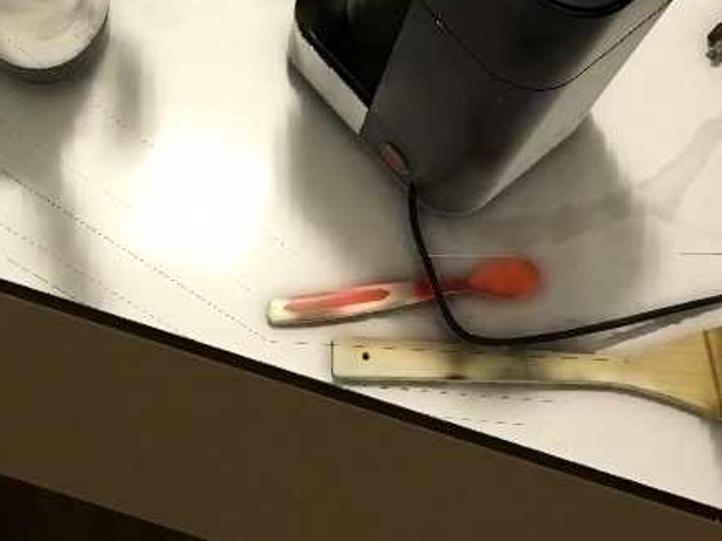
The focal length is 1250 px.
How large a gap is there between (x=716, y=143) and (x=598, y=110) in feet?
0.26

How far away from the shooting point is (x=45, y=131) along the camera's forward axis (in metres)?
0.74

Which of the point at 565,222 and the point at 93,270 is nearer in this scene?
the point at 93,270

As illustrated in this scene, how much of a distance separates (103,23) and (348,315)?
229 mm

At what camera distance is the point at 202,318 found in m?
0.72

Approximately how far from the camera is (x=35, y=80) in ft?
2.41

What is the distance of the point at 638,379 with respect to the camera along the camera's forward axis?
2.450 feet

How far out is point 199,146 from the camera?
2.473 ft

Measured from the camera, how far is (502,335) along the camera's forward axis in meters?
0.75

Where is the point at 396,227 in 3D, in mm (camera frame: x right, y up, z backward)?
(21, 26, -760)

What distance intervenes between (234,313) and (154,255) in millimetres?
58

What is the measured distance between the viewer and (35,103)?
74.4 centimetres

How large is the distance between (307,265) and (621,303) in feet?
0.63

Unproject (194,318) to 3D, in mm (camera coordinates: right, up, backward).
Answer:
(-96, -27, -721)

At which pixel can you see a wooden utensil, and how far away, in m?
[717,373], 0.756 m

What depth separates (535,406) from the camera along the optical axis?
2.430 ft

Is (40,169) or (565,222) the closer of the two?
(40,169)
